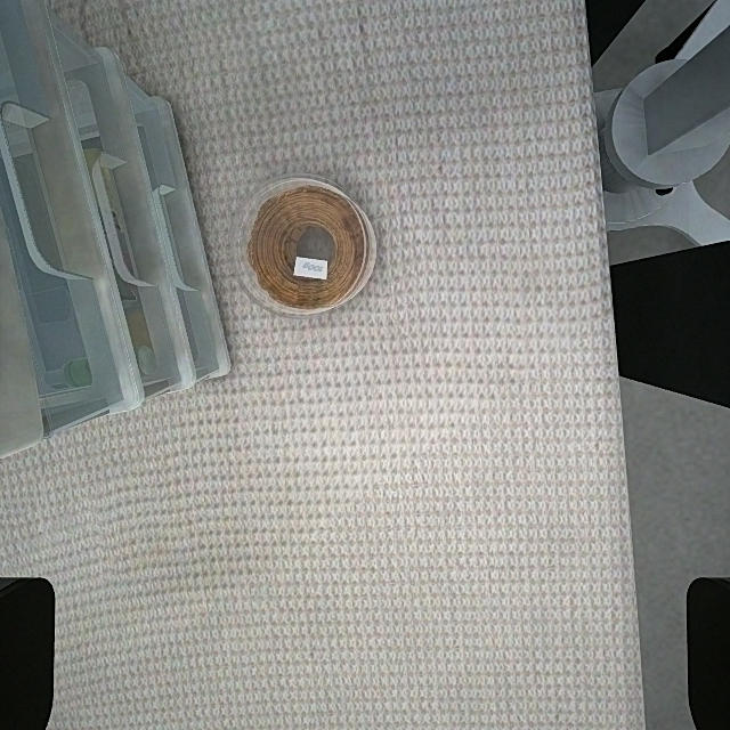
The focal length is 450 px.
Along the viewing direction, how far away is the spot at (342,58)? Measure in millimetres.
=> about 326 millimetres
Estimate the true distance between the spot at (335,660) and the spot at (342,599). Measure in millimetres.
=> about 57 millimetres
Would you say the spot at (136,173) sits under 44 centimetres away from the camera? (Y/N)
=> Y
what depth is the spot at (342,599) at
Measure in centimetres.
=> about 37.6 centimetres
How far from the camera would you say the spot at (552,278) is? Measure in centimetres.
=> about 33.4 centimetres
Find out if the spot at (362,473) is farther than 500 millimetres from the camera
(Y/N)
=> N
